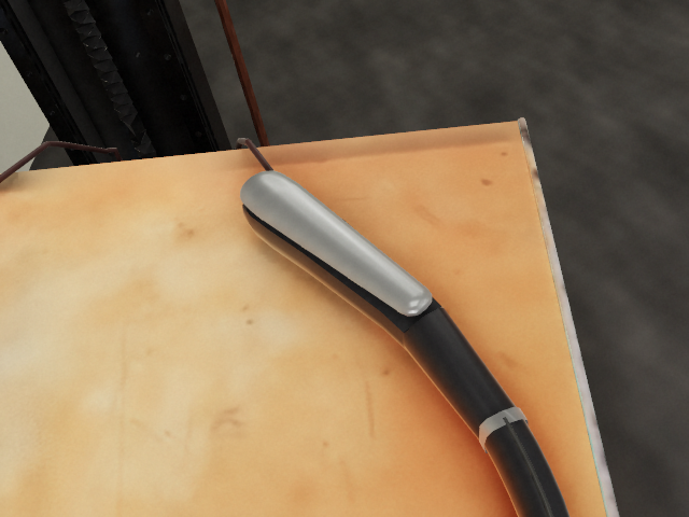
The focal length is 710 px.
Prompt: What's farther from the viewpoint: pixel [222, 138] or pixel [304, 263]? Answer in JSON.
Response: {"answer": "pixel [222, 138]"}

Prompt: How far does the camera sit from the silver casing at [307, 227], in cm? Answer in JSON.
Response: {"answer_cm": 16.2}

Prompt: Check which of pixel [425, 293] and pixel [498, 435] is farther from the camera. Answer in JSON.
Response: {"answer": "pixel [425, 293]"}

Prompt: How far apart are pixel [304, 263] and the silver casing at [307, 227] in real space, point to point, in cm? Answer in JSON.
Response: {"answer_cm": 0.9}

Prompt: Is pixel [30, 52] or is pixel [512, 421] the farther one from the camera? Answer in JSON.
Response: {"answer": "pixel [30, 52]"}

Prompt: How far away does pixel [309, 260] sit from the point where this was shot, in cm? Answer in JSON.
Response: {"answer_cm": 16.2}

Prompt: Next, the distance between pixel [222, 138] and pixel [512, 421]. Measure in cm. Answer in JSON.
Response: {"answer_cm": 57.5}

